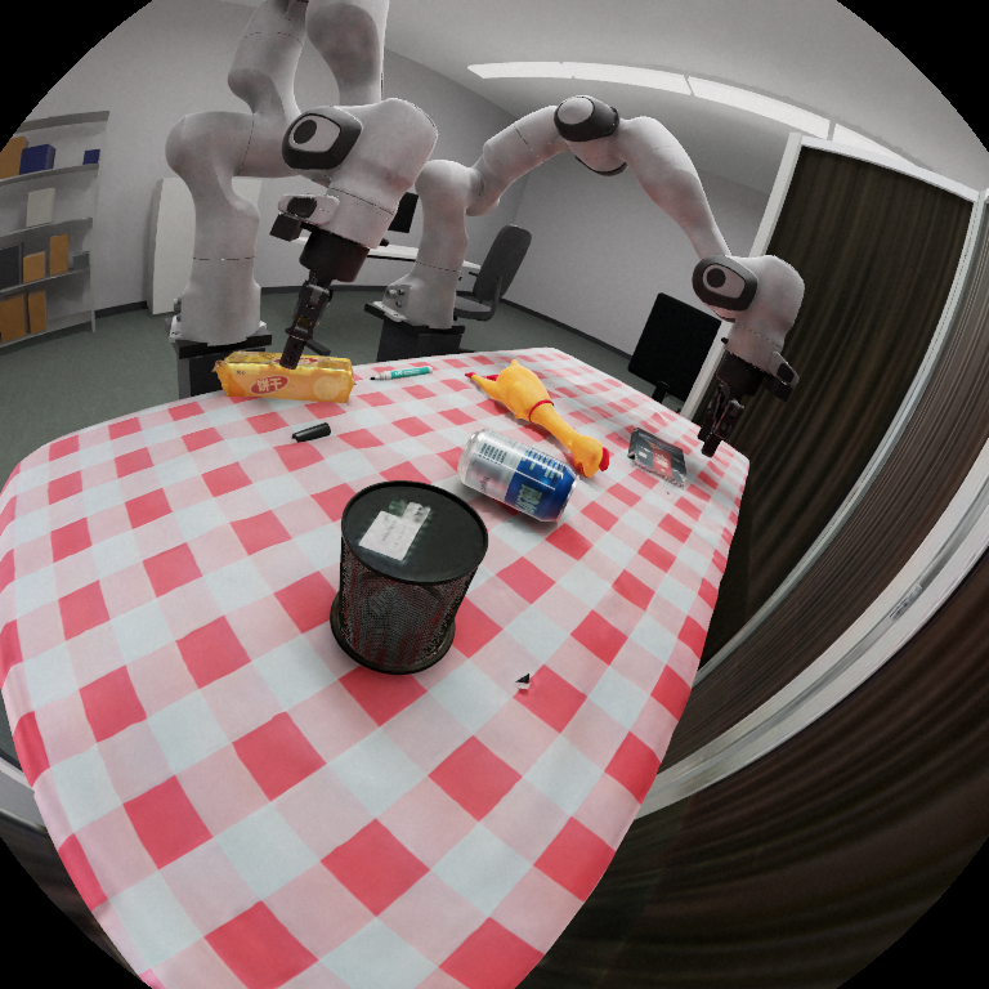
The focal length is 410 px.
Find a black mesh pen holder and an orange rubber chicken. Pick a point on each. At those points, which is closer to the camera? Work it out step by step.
Black mesh pen holder: at (393, 609), depth: about 20.7 cm
Orange rubber chicken: at (524, 397), depth: about 59.1 cm
Comparison: 20.7 < 59.1
Answer: black mesh pen holder
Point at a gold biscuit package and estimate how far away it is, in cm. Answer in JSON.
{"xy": [247, 368], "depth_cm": 42.7}
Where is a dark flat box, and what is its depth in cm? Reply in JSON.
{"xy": [645, 455], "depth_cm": 63.0}
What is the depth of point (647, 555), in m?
0.43
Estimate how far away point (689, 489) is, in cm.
61.1
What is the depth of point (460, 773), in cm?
20.2
